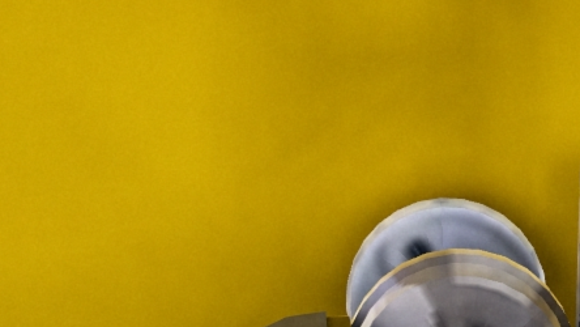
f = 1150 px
Going straight from the silvery-grey round disc at (434, 323) to the surface at (498, 226) covers 2.7 cm.
The silvery-grey round disc at (434, 323) has a depth from the camera of 12.2 cm.
The surface at (461, 272) and the surface at (498, 226) differ in depth, and the closer of them is the surface at (461, 272).
Judging by eye, the surface at (433, 294) is 12.1 cm from the camera.
The estimated depth of the surface at (408, 219) from the camera is 14.6 cm.
The estimated depth of the surface at (376, 258) from the camera is 14.7 cm.
In camera coordinates, the surface at (481, 237) has a depth of 14.5 cm.
